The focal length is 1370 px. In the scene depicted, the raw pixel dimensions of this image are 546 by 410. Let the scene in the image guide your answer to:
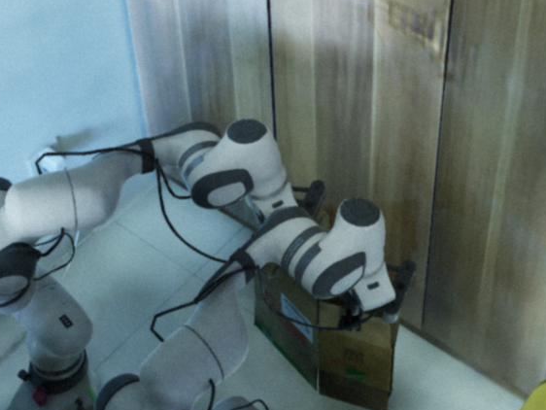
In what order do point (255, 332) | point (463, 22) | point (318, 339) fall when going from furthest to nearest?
point (255, 332) > point (318, 339) > point (463, 22)

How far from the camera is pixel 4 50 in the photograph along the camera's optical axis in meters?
2.729

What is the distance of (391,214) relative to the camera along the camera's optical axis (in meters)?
2.798

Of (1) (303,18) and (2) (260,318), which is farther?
(2) (260,318)

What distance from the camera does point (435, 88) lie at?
2.437m

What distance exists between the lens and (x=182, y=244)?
326.6 centimetres

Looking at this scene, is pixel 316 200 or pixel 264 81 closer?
pixel 316 200

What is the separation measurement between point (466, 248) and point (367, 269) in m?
0.398

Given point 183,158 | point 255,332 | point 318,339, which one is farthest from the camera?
point 255,332

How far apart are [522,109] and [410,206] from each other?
0.468 metres

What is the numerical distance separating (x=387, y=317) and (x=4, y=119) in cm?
95.1

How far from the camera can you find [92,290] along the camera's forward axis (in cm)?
319.1

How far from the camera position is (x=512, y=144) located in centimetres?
239.8

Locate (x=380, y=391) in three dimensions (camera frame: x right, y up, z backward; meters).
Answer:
(0.213, -0.369, -2.724)

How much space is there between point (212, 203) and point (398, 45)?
0.434m

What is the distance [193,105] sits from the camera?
3.036m

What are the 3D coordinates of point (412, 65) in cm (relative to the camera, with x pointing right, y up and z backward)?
(24.8, 24.8, -243.8)

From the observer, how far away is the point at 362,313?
251.4cm

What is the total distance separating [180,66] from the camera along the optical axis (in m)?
2.966

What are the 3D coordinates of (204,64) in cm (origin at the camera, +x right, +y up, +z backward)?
(-14.4, 29.6, -289.6)

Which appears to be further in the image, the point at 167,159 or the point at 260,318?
the point at 260,318

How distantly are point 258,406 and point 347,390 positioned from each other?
290 mm

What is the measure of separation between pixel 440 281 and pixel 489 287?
0.133 meters
